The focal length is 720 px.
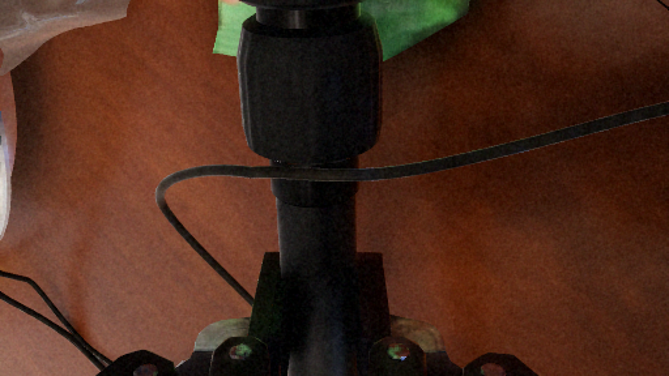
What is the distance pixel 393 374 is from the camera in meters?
0.140

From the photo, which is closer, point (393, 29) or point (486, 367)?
point (486, 367)

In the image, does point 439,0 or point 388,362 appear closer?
point 388,362

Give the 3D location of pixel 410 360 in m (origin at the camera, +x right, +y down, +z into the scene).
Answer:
(0.015, 0.035, 0.144)

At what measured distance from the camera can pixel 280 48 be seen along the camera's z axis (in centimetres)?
13.9

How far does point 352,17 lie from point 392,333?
2.75 inches

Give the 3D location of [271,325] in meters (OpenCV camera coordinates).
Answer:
(-0.014, 0.030, 0.158)

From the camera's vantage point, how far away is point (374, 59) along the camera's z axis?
14.6 cm

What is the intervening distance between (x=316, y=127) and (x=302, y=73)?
11 millimetres

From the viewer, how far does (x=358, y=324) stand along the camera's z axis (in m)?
0.166

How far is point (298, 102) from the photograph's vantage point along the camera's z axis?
0.466 feet

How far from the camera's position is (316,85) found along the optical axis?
0.141 m

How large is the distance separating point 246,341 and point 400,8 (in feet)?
0.277

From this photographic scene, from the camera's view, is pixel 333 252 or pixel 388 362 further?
pixel 333 252

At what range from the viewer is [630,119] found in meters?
0.139

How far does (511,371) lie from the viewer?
14.1 centimetres

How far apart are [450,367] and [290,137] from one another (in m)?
0.058
